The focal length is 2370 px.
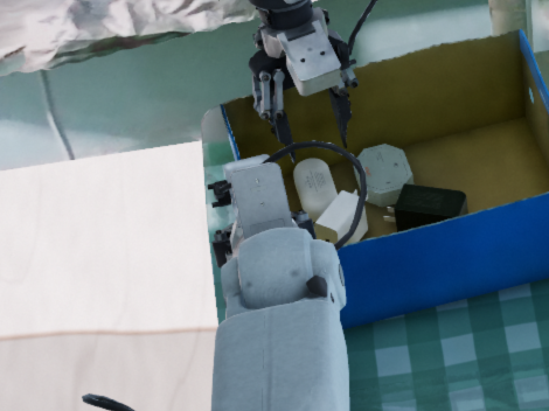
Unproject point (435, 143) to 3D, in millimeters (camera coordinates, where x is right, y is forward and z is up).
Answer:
(164, 2435, 64)

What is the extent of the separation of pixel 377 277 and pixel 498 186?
0.700 feet

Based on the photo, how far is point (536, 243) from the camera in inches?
88.40

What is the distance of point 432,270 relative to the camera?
2.239 metres

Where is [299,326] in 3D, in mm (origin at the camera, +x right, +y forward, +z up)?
(19, 1831, -93)

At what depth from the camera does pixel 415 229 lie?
2193mm

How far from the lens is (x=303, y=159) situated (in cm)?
242.0

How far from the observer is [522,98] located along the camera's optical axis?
2.427 meters

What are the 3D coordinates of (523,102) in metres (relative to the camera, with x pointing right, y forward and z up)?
(0.254, 2.430, 0.105)

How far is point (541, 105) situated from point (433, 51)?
121mm

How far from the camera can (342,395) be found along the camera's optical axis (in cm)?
180.4

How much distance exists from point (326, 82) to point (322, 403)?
1.730ft

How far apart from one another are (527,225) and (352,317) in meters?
0.188

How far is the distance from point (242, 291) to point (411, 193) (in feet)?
1.465

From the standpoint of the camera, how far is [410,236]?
7.212 ft

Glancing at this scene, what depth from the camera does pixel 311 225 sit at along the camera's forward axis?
2.138 m

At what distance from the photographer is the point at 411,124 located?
2.421 m
